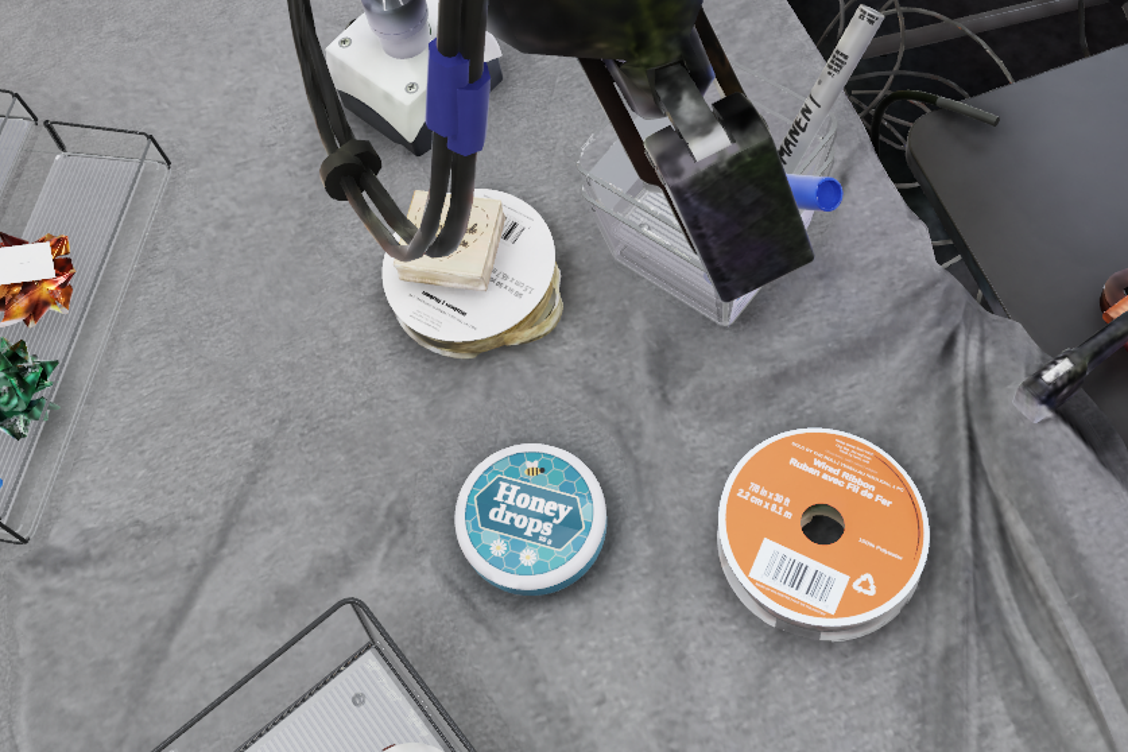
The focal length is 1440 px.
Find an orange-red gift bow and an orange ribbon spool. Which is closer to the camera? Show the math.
Orange-red gift bow: pixel (15, 262), depth ≈ 83.7 cm
Orange ribbon spool: pixel (779, 500), depth ≈ 70.7 cm
Depths: 70.7 < 83.7
Answer: orange ribbon spool
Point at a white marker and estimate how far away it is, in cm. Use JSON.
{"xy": [822, 107], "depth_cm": 71.7}
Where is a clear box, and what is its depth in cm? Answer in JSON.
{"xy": [690, 289], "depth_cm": 76.7}
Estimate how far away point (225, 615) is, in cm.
75.3
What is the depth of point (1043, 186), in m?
0.80
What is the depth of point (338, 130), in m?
0.38
